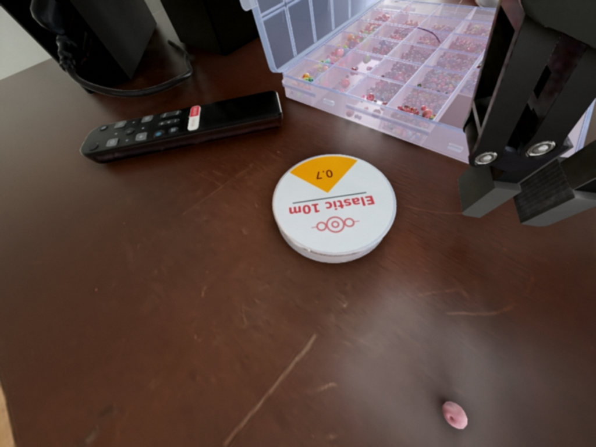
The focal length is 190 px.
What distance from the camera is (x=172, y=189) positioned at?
0.453 ft

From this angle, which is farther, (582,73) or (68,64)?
(68,64)

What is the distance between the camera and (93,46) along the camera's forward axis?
0.195 meters

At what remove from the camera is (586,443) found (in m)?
0.065

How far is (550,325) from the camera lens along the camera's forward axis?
80mm

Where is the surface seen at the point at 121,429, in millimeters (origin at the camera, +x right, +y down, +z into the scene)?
(-72, 85, 78)

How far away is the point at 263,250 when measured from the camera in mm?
109

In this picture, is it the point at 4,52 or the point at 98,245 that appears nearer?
the point at 98,245

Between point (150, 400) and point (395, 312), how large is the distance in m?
0.114

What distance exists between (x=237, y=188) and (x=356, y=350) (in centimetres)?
11.6

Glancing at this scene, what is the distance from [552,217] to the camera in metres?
0.069

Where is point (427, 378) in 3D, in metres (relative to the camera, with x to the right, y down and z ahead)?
(0.052, 0.062, 0.076)

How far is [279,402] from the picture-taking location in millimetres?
77

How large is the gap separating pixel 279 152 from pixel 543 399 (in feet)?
0.575

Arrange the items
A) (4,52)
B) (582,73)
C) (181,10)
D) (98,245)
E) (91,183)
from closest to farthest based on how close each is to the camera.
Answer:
(582,73) < (98,245) < (91,183) < (181,10) < (4,52)

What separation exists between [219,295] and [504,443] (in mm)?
124

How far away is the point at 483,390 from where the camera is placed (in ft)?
0.240
